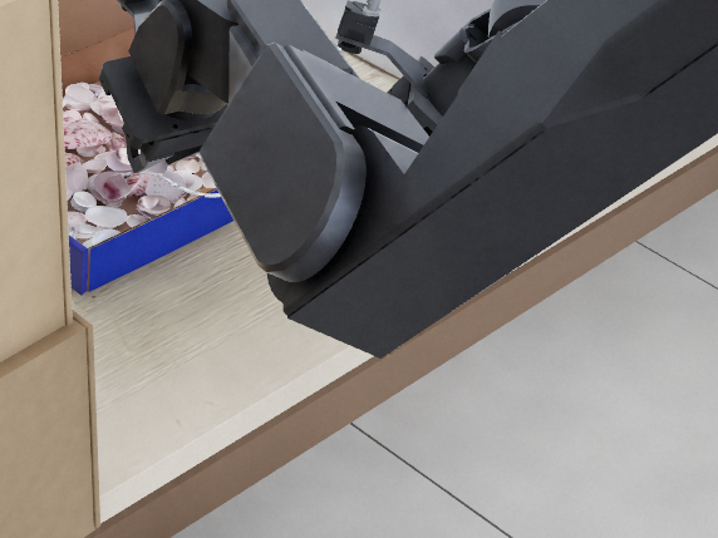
### How far would I have to move to get from the brown cardboard box at pixel column 30, row 489 to the point at column 305, row 514 in a straight line?
A) 2232 mm
B) 1176 mm
B

### distance from camera to the point at column 683, row 325?
A) 2664 mm
B) 4826 mm
C) 812 mm
D) 1471 mm
A

### Where along the depth axis is the brown cardboard box at pixel column 30, row 489, counting from the camera?
A) 243 mm
B) 1139 mm
C) 112 mm
D) 526 mm
B

### Depth-wise, which is further back, the point at column 305, row 514 or the point at column 648, row 148?
A) the point at column 305, row 514
B) the point at column 648, row 148
A

### What's the depth to the point at column 52, row 358?
A) 377 mm
B) 1093 mm
C) 642 mm
D) 1860 mm
B

### What's the depth of the point at column 669, row 63 in this frame?
A) 1281 mm
B) 2974 mm
C) 1952 mm
D) 841 mm
D

### How far does the point at column 10, row 262 lie from the point of view of this shot?
A) 425 mm
B) 272 mm
C) 664 mm
D) 1039 mm
D

